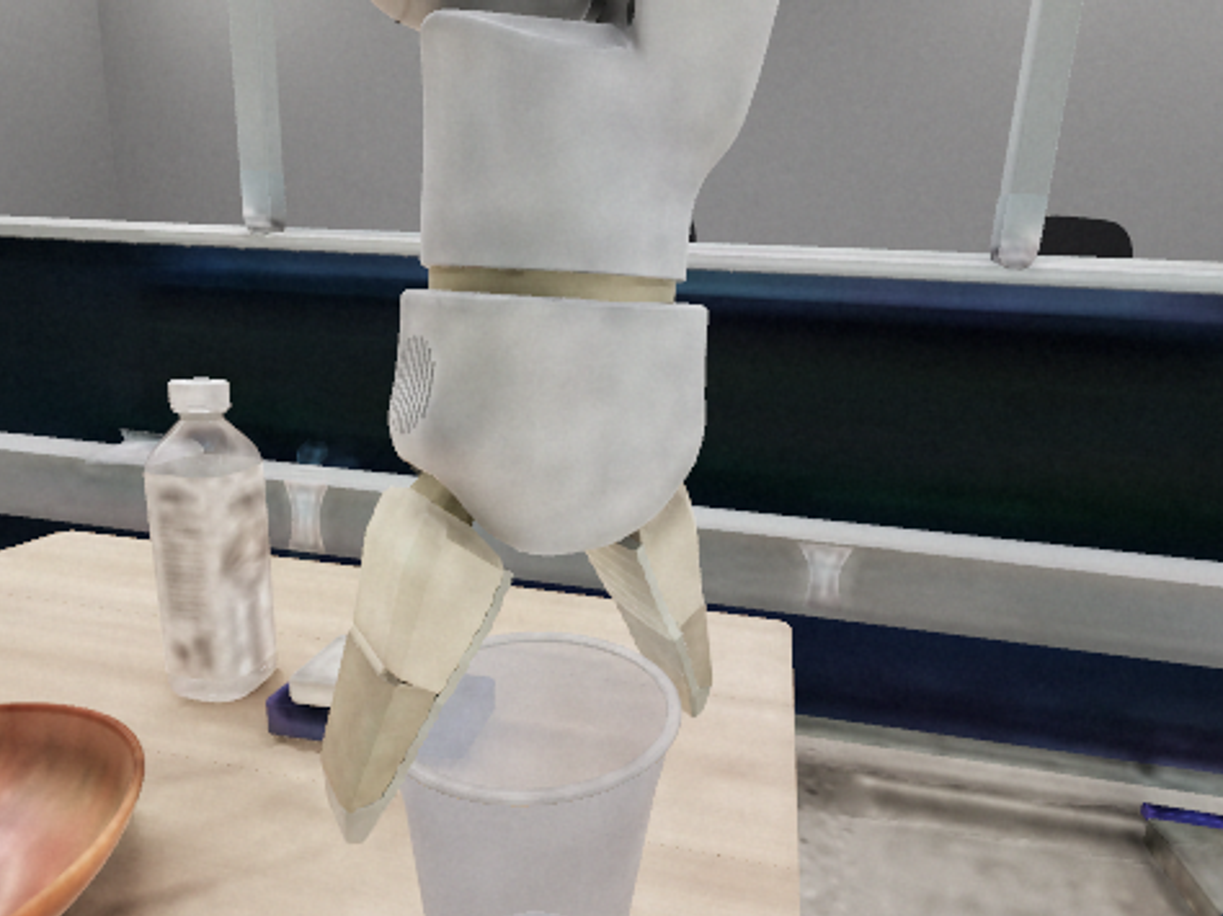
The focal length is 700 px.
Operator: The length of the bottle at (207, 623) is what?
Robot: Maybe 7.9 inches.
